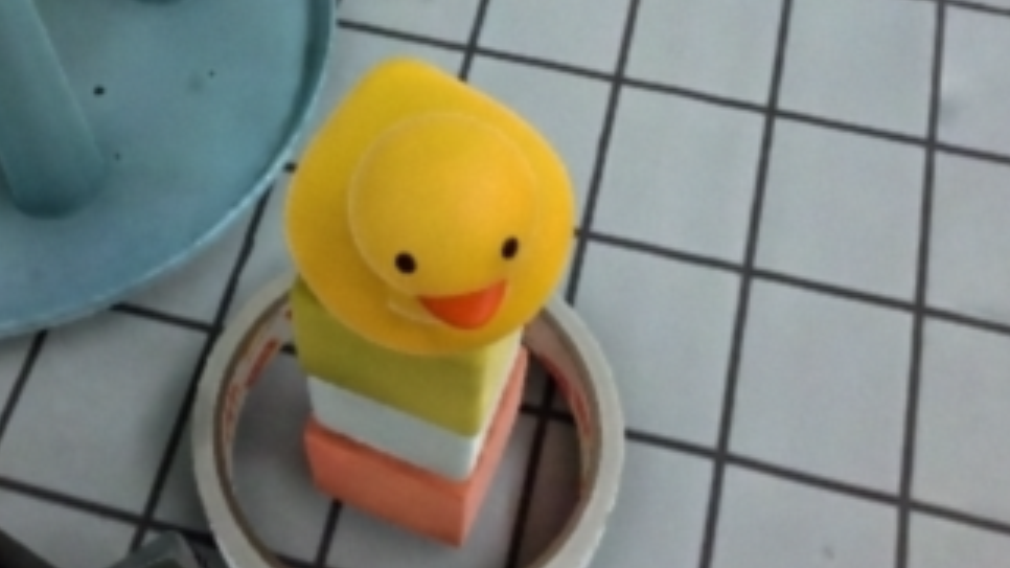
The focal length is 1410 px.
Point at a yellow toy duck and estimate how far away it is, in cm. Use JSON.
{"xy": [384, 180], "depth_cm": 19.4}
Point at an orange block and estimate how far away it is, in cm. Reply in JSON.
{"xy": [409, 506], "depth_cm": 28.7}
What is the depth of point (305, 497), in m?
0.306
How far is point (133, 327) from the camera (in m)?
0.329
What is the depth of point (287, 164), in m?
0.353
